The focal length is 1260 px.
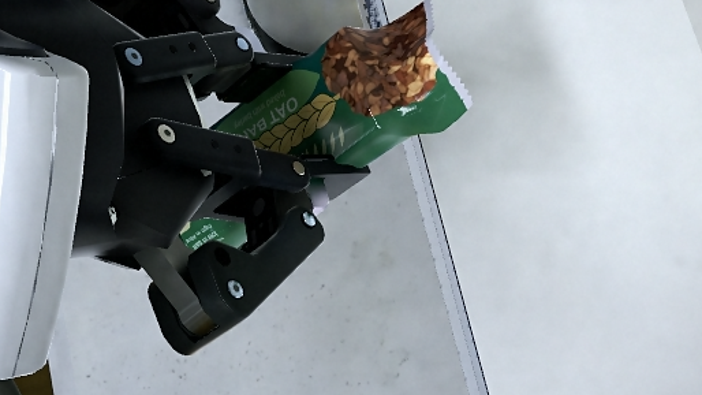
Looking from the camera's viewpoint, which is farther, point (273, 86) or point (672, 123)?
point (672, 123)

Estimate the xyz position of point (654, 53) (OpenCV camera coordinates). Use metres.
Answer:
(0.121, -0.057, 0.500)

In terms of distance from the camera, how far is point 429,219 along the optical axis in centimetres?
52.2

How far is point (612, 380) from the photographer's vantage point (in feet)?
1.521

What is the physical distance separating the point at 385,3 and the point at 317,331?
64.8 centimetres

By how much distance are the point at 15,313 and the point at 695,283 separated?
0.989 ft

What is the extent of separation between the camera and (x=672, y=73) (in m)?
0.498

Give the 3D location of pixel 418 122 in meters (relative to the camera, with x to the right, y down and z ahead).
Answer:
(0.022, -0.025, 0.412)

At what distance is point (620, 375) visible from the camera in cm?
46.4

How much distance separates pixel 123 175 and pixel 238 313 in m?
0.049

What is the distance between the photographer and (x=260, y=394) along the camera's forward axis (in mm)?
1108

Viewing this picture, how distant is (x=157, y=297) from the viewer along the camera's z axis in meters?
0.359

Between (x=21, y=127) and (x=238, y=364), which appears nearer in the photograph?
(x=21, y=127)

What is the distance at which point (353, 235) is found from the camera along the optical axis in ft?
3.764

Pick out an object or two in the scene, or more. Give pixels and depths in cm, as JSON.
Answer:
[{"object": "green packet", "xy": [350, 79], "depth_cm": 41.5}]

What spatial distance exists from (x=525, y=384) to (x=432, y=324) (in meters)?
0.662

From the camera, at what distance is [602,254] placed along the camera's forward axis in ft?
1.565

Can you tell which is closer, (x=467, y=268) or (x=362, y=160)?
(x=362, y=160)
